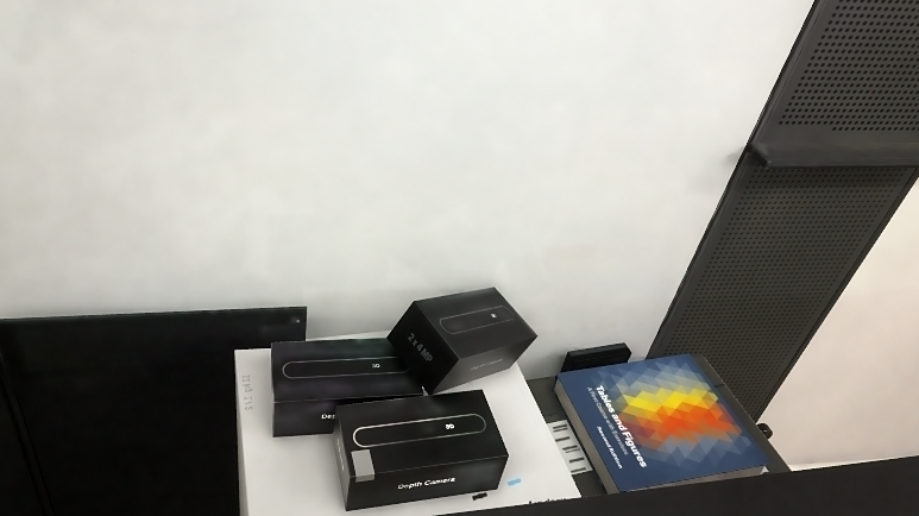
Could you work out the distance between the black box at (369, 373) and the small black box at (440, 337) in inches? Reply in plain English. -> The vector from the black box at (369, 373) to the small black box at (440, 337) has a length of 4.5 inches.
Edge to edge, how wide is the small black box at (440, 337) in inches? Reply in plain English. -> The small black box at (440, 337) has a width of 4.9 inches.
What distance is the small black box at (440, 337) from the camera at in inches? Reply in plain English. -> From the lens, the small black box at (440, 337) is about 36.1 inches away.
